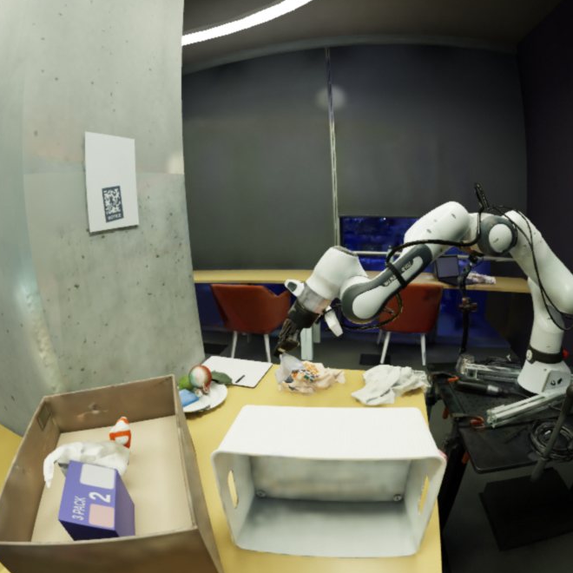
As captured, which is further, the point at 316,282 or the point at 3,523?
the point at 316,282

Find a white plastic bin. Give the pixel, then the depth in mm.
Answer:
[308,473], 640 mm

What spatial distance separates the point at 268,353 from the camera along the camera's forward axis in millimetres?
2870

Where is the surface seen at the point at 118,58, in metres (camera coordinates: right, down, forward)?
(-0.523, -0.721, 0.792)

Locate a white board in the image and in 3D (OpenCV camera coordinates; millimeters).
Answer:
[245, 367], at (-171, 332, 1342)

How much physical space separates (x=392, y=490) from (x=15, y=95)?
126.0cm

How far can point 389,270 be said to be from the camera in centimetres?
75.4

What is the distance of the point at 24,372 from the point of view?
718 millimetres

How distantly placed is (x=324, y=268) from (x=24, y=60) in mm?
932

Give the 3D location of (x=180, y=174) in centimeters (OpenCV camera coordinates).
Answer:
(-41.1, -44.0, 121.1)

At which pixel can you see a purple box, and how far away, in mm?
(89, 499), 382 mm

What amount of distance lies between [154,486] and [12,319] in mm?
569

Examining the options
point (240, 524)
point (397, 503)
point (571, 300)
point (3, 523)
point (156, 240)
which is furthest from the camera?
point (156, 240)

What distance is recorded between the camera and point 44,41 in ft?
1.718

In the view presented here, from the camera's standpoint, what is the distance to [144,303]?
40.86 inches

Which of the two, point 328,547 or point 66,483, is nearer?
point 66,483

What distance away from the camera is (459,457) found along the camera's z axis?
0.954 metres

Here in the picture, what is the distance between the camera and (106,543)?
0.312 m

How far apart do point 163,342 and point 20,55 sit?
1.017 m

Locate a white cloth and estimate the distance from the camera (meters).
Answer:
[379,377], 1.142 meters

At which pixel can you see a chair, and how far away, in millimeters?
(246, 303), 2687 millimeters

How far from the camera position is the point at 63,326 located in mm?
711
